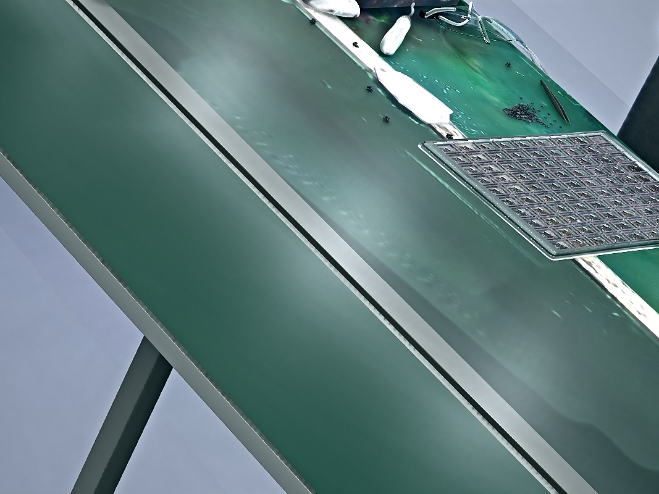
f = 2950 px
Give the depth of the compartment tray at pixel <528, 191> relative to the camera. approximately 14.1 feet
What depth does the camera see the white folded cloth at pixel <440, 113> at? approximately 14.5 feet
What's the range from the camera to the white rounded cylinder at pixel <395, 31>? approximately 14.9 feet
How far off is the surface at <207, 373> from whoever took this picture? approximately 11.4 feet
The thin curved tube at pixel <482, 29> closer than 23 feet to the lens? yes
